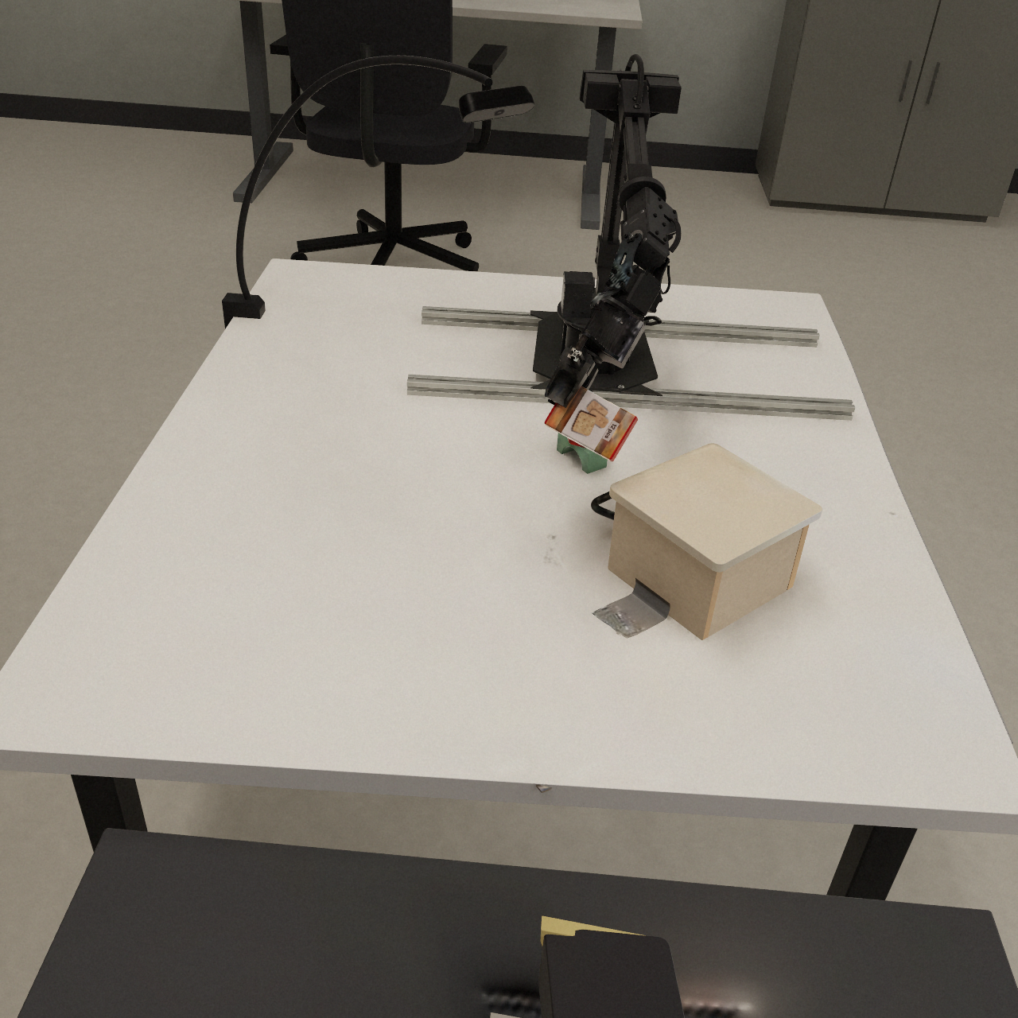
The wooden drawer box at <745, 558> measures 213 mm across.
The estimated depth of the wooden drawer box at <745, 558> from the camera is 944 mm.
